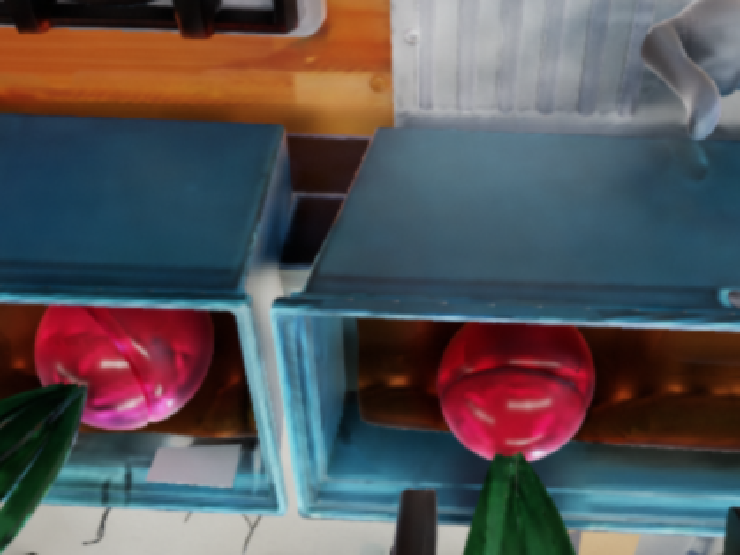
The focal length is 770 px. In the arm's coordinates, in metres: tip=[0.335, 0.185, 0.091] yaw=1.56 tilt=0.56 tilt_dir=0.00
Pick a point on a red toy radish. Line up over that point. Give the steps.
Red toy radish: pixel (500, 407)
Where the gripper would land: (550, 308)
Offset right in the picture ≈ -0.012 m
Offset up in the picture ≈ -0.036 m
Picture right, in the arm's axes = (cos(yaw), sin(yaw)) = (cos(1.56), sin(1.56)) = (0.011, 1.000)
Picture up, in the arm's axes = (-sin(yaw), cos(yaw)) = (-1.000, 0.011)
Move = offset right × picture right + offset up × picture up = -0.012 × (0.011, 1.000) + (-0.036) × (-1.000, 0.011) = (0.036, -0.012) m
New position = tip + move = (0.335, 0.185) + (0.036, -0.012) = (0.371, 0.173) m
Distance to move = √(0.036² + (-0.012)²) = 0.038 m
Lined up already (within 0.02 m)? 0.038 ≥ 0.02, so no
